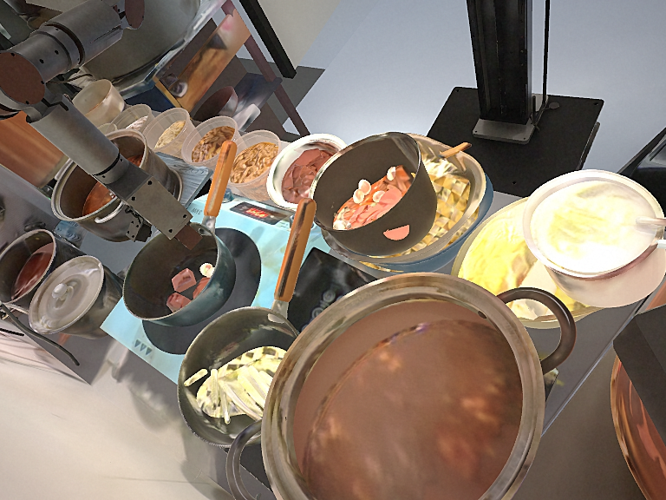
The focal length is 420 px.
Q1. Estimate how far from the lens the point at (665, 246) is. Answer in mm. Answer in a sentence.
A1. The distance from the camera to the point at (665, 246) is 428 millimetres.

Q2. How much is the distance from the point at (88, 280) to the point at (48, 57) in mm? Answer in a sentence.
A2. distance from the point at (88, 280) to the point at (48, 57) is roughly 479 millimetres

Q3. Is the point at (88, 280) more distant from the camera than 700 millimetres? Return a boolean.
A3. True

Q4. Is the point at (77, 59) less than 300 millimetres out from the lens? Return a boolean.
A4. False

